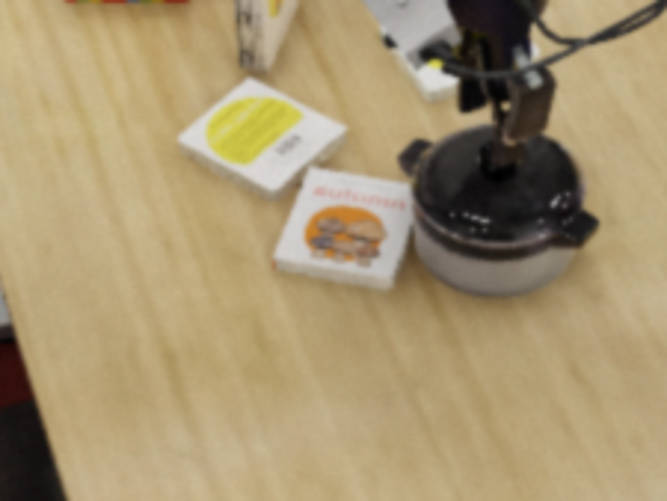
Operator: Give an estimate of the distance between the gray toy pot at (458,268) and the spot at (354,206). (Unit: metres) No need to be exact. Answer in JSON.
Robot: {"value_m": 0.1}
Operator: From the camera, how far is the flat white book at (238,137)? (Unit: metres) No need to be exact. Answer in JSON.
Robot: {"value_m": 2.0}
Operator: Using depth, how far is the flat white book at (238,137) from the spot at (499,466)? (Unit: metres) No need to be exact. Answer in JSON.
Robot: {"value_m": 0.4}
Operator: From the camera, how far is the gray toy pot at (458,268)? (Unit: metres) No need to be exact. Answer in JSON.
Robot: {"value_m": 1.9}
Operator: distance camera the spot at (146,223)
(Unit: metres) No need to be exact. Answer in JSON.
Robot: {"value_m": 2.0}
